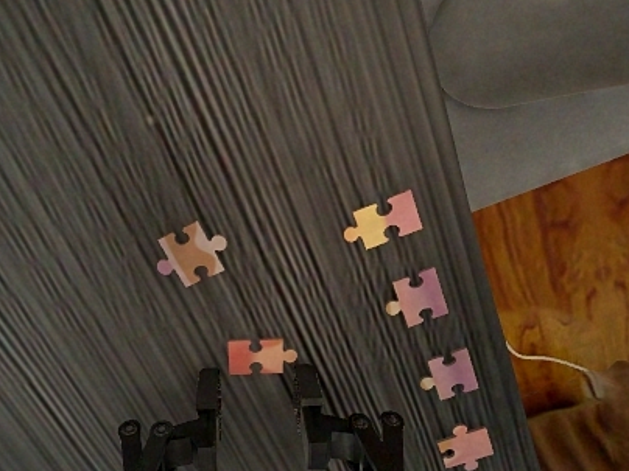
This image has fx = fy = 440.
Input: pixel (474, 378) vs pixel (139, 429), which is further away
Output: pixel (474, 378)
Input: How much extra depth does pixel (555, 33) have over pixel (385, 460)?
Output: 34.6 cm
Input: Would you say pixel (579, 89) or pixel (321, 437) is farther from the camera?
Output: pixel (579, 89)
Input: Not the pixel distance, the real one: how far is pixel (579, 89) from pixel (139, 429)?
Output: 57.0 cm
Input: How far away does pixel (511, 2) sit from the point where this was shot?
Output: 50.1 cm
Input: Judging from the image, how far is pixel (385, 460) from pixel (321, 437)?
Output: 2.0 cm
Input: How far do you reckon pixel (474, 378) is from pixel (511, 2)?
Output: 45.6 cm
